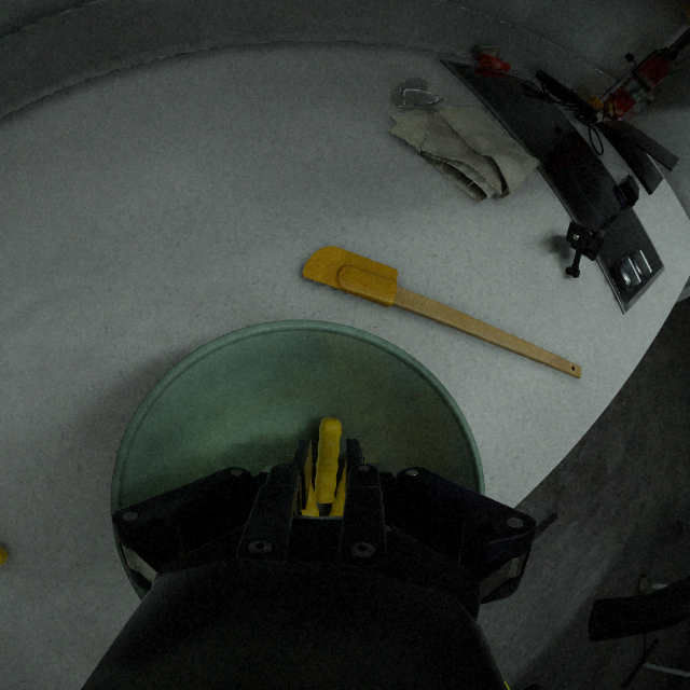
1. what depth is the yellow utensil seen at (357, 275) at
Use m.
0.254m
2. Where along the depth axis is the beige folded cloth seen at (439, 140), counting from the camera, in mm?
338mm
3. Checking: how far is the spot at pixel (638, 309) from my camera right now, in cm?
39.3cm
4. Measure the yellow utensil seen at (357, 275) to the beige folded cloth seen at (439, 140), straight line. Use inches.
8.7in
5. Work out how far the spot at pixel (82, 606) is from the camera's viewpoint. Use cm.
14.0cm
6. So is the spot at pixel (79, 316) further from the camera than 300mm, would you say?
No
